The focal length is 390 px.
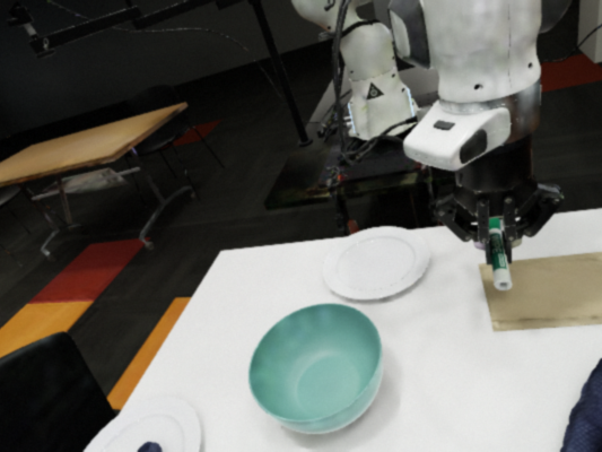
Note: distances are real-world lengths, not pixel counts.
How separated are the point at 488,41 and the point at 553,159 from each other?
2.031m

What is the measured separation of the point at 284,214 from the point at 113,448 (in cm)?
192.2

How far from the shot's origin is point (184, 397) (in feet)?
1.901

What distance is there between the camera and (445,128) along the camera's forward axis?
0.350 meters

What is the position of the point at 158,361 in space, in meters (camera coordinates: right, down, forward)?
(-0.237, 0.226, 0.660)

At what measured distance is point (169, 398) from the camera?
57.1 cm

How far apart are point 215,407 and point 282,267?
0.287 metres

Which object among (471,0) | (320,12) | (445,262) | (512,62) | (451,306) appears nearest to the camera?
(471,0)

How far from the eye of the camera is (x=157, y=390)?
23.93 inches

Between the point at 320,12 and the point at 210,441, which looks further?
the point at 320,12

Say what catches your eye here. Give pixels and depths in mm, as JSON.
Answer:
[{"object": "white plate", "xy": [401, 255], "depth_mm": 671}, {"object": "teal bowl", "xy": [329, 351], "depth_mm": 551}, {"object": "marker", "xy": [502, 266], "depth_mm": 446}, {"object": "brown paper", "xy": [566, 281], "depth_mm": 516}]

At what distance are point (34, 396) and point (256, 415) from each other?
1.587 ft

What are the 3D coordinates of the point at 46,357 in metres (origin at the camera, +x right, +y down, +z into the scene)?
(-0.469, 0.244, 0.736)

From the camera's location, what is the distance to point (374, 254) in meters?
0.697

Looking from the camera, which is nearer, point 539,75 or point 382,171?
point 539,75

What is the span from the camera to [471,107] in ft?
1.116

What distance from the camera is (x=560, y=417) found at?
15.49 inches

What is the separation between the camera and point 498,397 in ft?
1.412
